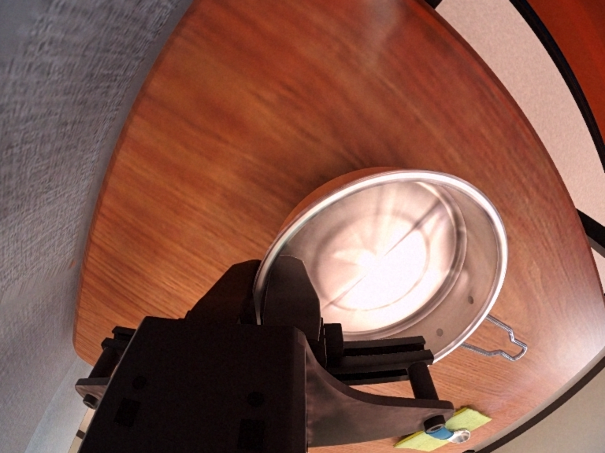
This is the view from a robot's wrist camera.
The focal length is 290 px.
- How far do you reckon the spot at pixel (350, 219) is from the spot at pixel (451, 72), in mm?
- 88 mm
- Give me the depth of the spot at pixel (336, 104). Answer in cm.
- About 11.9 cm from the camera.
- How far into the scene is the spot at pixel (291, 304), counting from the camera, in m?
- It's 0.078 m away.
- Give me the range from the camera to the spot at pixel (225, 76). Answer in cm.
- About 11.3 cm.
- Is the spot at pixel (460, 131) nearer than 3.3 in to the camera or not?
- No
